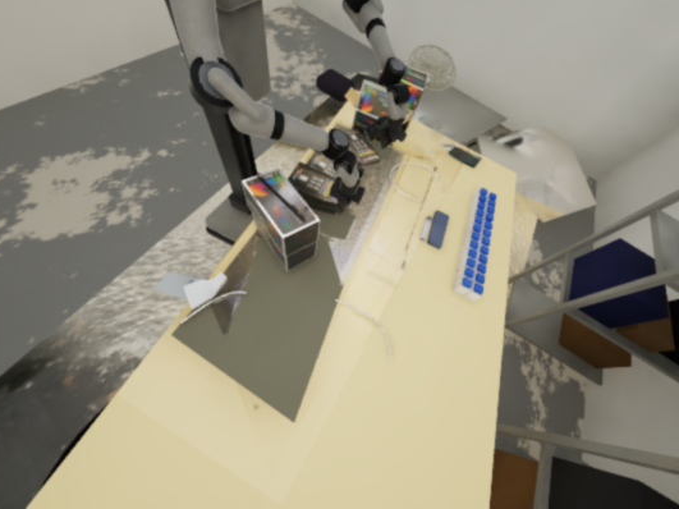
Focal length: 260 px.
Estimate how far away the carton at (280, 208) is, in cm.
64.3
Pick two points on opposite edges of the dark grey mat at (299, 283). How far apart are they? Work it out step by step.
Real size ≈ 99.2 cm
Edges: (232, 378), (396, 149)
Size in the image = √((396 − 232)² + (378 − 149)²) = 282 px
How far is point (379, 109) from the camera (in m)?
1.007
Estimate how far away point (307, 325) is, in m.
0.710
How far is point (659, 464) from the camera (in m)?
0.660
